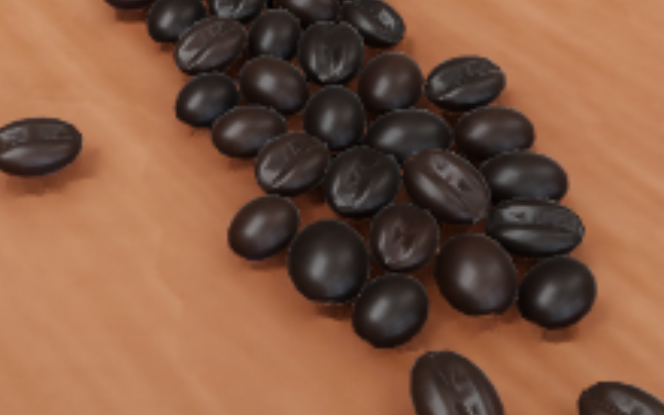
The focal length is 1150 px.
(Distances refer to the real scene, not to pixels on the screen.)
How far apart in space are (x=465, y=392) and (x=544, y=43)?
0.195 feet

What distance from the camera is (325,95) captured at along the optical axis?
138 mm

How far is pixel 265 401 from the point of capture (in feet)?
0.38

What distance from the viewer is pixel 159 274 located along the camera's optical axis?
12.4 centimetres

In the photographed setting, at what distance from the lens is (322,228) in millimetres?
124

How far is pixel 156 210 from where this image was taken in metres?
0.13

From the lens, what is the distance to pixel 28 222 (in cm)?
12.7

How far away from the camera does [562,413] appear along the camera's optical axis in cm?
11.7

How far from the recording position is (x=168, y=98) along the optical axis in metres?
0.14

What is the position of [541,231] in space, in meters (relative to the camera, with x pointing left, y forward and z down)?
(-0.022, 0.127, 0.002)

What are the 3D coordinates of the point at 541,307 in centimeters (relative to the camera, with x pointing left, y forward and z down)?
(-2.1, 12.1, 1.0)

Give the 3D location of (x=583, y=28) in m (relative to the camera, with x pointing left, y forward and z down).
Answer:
(-0.033, 0.157, -0.024)

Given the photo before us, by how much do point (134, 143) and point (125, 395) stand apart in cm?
3.5

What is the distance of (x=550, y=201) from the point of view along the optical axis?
0.13 meters
